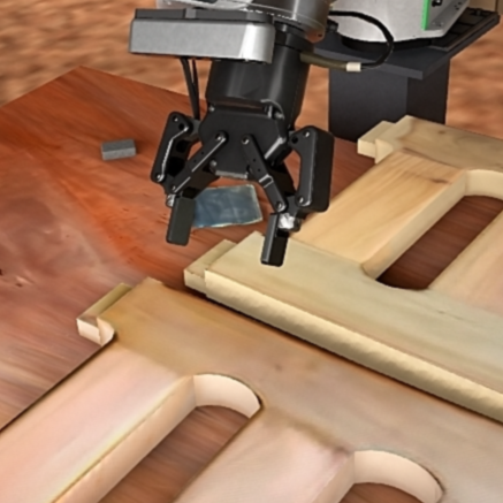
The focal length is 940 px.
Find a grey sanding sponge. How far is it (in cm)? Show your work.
Pixel: (129, 145)
Edge pixels: (101, 151), (135, 147)
Apparent size = sqrt((135 - 101)^2 + (151 - 147)^2) = 34 px
Actual size ≈ 4.2 cm
Distance from the camera = focal length * actual size / apparent size = 940 * 4.2 / 34 = 116.1 cm
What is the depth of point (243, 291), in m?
0.877
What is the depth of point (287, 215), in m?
0.683
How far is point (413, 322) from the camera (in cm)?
80.8
